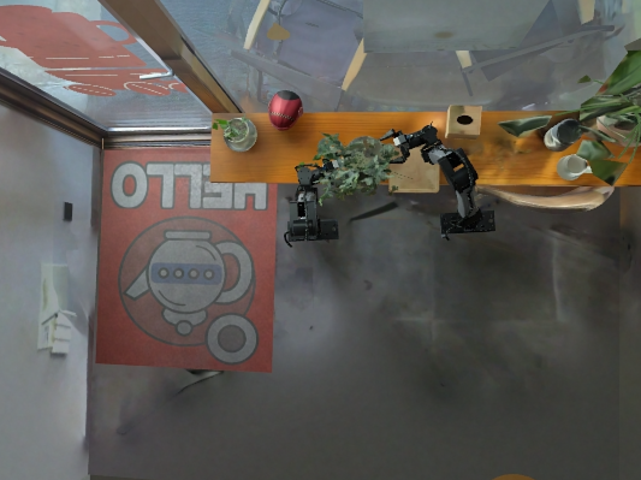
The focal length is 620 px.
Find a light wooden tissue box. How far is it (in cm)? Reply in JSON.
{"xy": [463, 122], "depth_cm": 248.9}
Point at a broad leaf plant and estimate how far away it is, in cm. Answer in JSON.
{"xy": [635, 99], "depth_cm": 226.2}
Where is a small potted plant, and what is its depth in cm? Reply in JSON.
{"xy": [236, 125], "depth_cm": 254.9}
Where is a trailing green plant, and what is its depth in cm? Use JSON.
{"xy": [374, 159], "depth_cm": 232.0}
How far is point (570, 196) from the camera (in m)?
2.489
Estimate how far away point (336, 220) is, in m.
2.540
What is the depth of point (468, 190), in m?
2.169
